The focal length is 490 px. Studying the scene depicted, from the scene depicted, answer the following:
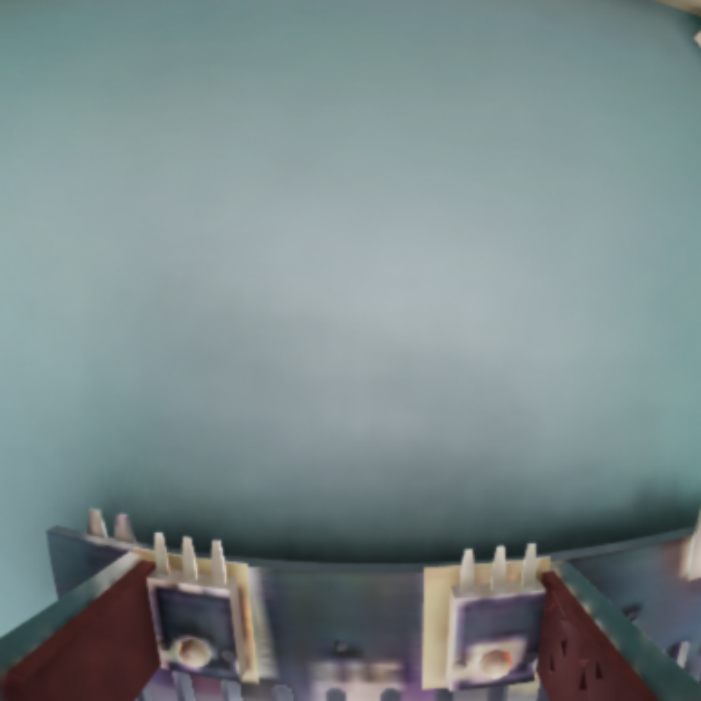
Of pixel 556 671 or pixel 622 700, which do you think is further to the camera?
pixel 556 671

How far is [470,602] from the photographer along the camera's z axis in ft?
0.241

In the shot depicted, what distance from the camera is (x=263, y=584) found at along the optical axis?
0.081 meters

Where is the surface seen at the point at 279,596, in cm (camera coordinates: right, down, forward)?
(-1.3, 4.5, 8.1)

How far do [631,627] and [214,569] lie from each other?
6.7cm

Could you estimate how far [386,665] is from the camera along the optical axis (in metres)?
0.080

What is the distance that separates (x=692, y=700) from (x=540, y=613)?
39 millimetres

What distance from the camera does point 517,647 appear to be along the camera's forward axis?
0.073 metres

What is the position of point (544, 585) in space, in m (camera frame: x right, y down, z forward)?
(0.033, 0.043, 0.075)

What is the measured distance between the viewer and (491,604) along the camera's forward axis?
2.89 inches

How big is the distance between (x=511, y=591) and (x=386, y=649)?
2.6 centimetres

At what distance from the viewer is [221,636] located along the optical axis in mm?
76

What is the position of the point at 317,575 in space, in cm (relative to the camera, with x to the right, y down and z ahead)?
(-0.6, 4.0, 8.1)

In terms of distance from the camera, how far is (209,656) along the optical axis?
2.97 inches

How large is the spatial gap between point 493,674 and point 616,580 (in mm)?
29

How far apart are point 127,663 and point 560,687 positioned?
0.070 m

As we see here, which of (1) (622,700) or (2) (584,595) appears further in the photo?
(2) (584,595)

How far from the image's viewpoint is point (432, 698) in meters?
0.079

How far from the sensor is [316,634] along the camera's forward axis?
81 mm

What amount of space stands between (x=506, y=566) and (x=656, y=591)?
3.5 centimetres
